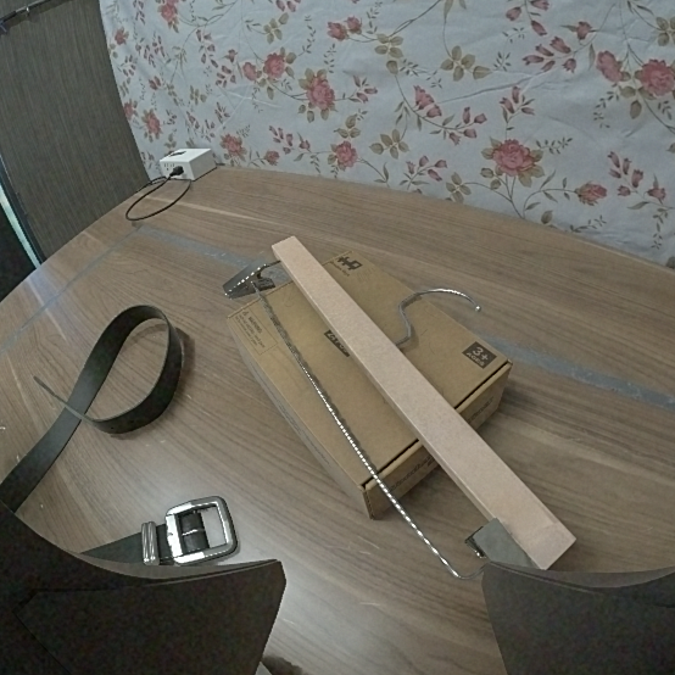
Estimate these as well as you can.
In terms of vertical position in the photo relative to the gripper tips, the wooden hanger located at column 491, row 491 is further up.
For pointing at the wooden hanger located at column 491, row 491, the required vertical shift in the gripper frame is down.
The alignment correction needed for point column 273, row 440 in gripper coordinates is 9.9 cm left and 6.3 cm down.
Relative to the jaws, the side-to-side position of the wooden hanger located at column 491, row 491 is 5.7 cm right.
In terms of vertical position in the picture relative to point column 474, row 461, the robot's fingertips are further down.
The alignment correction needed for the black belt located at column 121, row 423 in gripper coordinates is 25.7 cm left and 5.6 cm down.
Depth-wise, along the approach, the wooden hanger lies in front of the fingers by 8.3 cm.
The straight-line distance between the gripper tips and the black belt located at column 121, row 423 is 31.6 cm.
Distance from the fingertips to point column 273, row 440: 22.4 cm.
